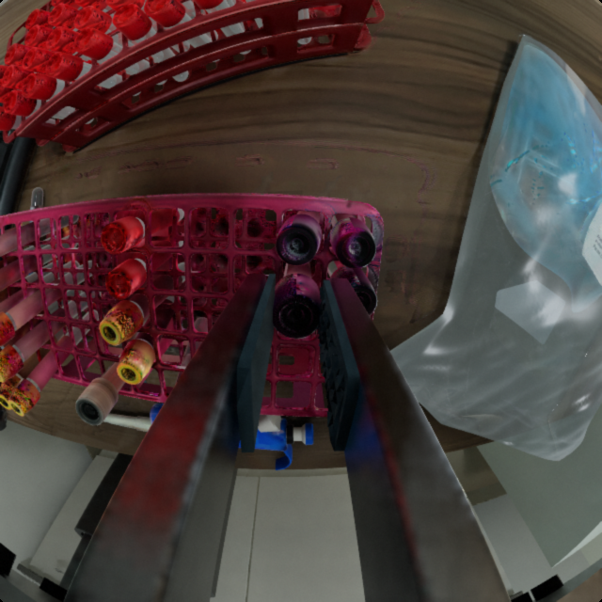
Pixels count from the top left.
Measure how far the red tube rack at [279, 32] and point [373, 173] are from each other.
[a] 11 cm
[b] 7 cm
[a] 11 cm
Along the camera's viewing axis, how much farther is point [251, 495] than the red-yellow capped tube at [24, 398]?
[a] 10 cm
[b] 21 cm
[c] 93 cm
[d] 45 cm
[c] 93 cm
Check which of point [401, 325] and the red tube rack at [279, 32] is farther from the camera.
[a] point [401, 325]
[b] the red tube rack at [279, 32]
[a] point [401, 325]
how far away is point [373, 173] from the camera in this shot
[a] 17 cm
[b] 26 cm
[a] 17 cm
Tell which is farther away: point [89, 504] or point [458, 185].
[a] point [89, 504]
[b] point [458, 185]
[a] point [89, 504]
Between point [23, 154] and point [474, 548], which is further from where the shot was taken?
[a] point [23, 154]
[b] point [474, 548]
[a] point [23, 154]
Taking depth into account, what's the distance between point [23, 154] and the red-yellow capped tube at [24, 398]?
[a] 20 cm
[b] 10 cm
[a] 20 cm
